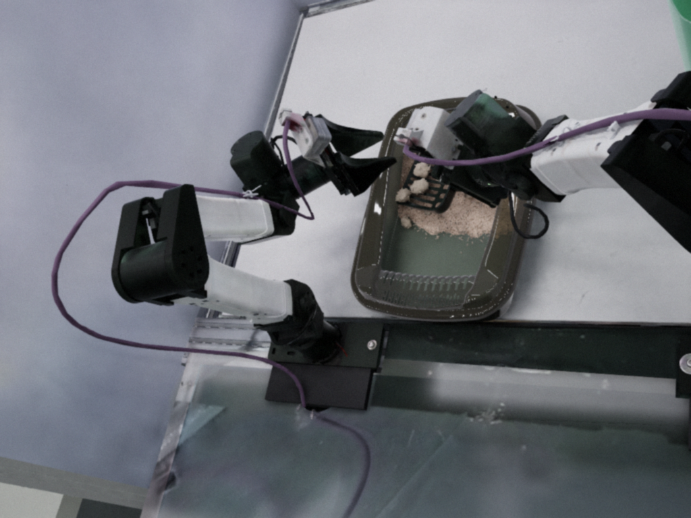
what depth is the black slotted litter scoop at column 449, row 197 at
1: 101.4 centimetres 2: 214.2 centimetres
1
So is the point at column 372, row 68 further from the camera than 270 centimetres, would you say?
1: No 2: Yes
1
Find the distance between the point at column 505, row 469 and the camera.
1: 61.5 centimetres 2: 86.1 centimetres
2
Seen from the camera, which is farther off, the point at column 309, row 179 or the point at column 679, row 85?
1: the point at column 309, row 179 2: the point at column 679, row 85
1
